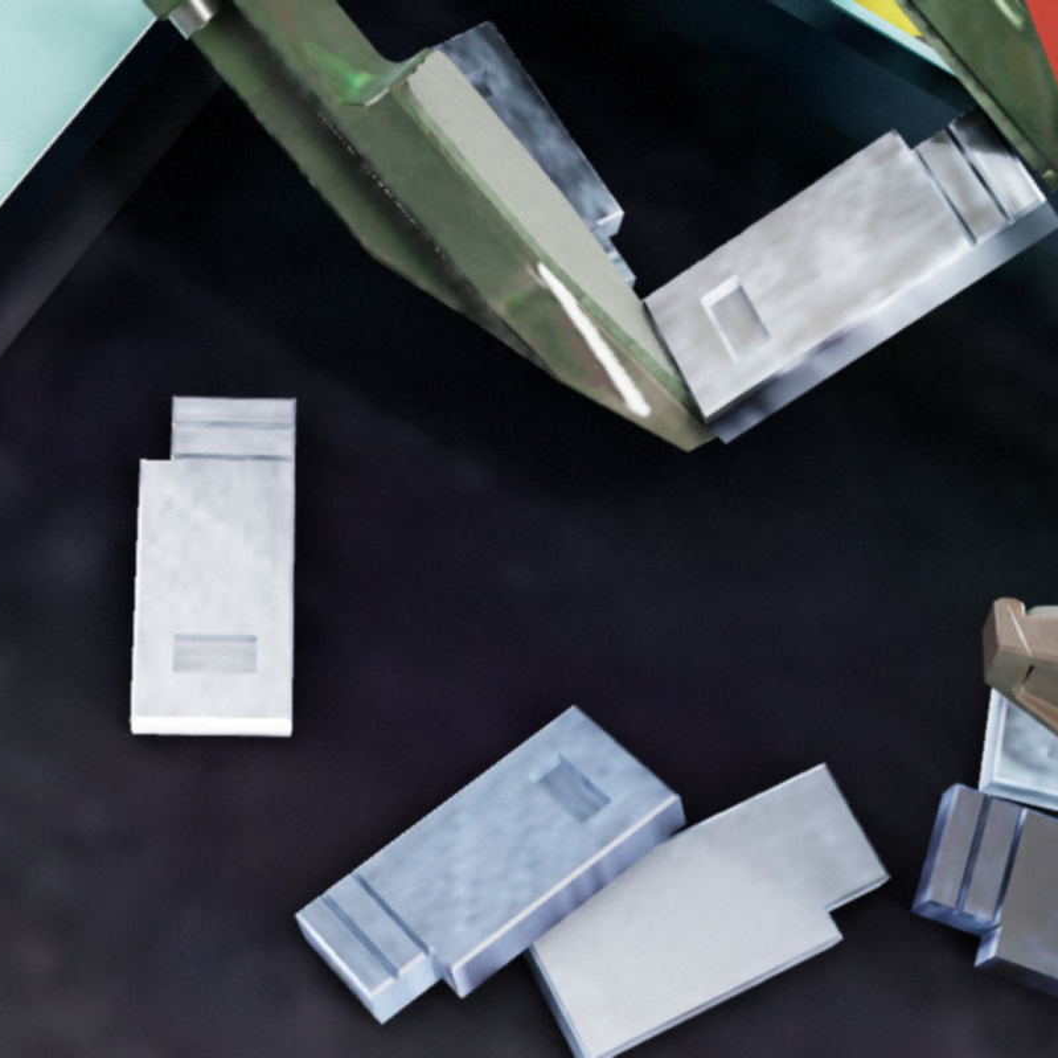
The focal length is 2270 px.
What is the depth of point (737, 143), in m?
0.303
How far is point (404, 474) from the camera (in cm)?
28.3
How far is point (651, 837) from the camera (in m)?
0.257
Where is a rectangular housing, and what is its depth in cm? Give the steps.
Position in the image: (472, 899)
Edges: (344, 982), (638, 760)
Apparent size = sqrt((638 - 344)^2 + (982 - 760)^2) = 368 px
Physical size ≈ 4.2 cm
Distance = focal length * physical size / apparent size = 2270 * 4.2 / 368 = 25.9 cm
